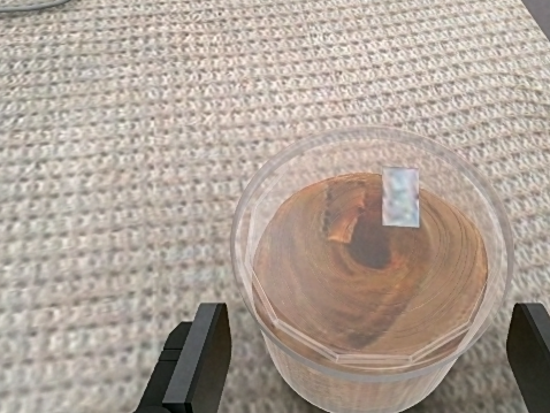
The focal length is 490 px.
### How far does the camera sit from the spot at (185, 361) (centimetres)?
Around 12.7 centimeters

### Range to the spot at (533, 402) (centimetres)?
Around 12.4 centimeters

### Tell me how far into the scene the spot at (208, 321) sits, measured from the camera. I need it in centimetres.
Around 13.9 centimeters

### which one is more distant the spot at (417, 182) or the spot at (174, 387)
The spot at (417, 182)

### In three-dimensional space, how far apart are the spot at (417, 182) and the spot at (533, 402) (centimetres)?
Around 7.0 centimeters

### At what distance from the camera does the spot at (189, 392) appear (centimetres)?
Around 11.8 centimeters

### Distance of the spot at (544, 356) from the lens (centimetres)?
Around 11.7 centimeters

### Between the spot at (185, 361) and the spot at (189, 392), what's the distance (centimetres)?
Around 1.0 centimeters

